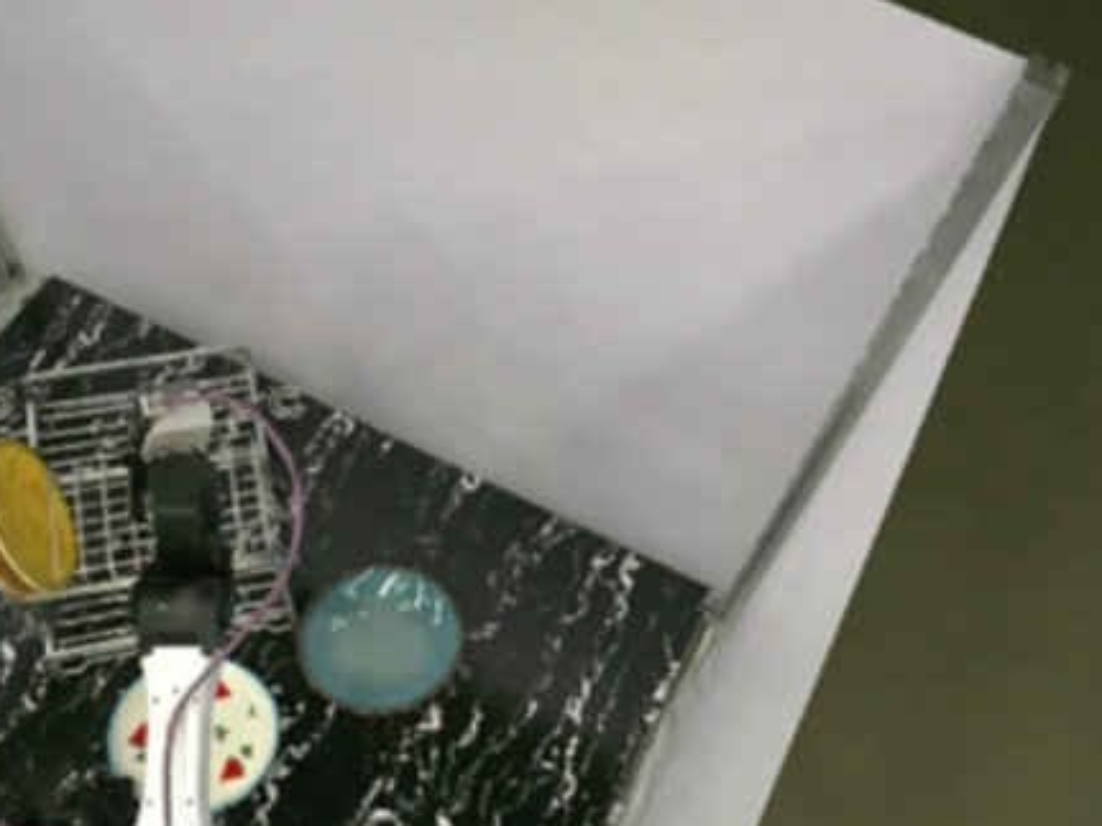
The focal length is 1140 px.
- the blue plate near (361, 622) measured width: 0.7 feet
- less depth (the yellow woven plate near (16, 497) vs the blue plate near (361, 622)): The yellow woven plate
- the silver metal dish rack near (44, 630) distance from lens: 4.6 feet
